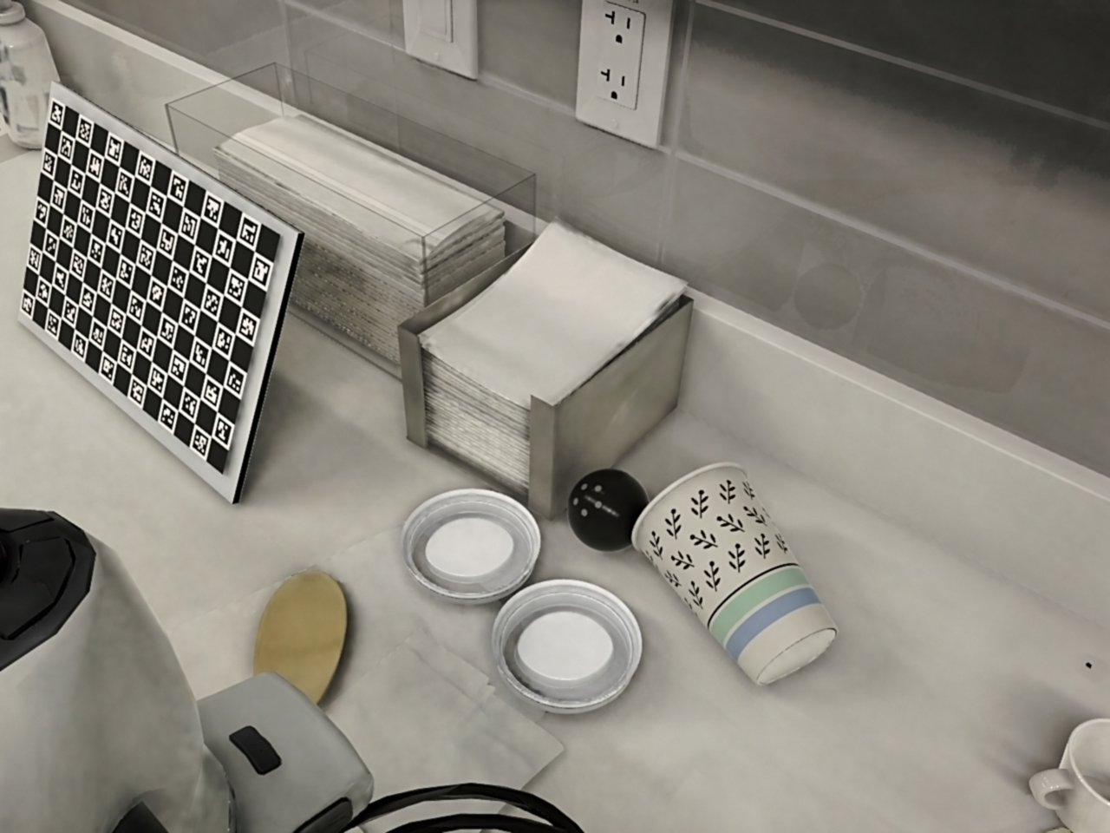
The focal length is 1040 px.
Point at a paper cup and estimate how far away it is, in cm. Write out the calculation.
Position in the image: (695, 514)
Endpoints: (674, 481), (786, 675)
Size in the image = √((786 − 674)² + (675 − 481)²) = 224 px
Physical size ≈ 13.7 cm
Distance = focal length × physical size ÷ size in the image = 1040 × 13.7 ÷ 224 = 63.6 cm
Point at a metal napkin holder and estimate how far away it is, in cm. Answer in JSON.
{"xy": [612, 421], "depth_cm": 74.3}
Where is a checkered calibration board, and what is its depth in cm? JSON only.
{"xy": [116, 271], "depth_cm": 78.0}
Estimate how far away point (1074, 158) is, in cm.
56.1
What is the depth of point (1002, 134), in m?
0.578
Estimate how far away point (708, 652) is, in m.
0.663
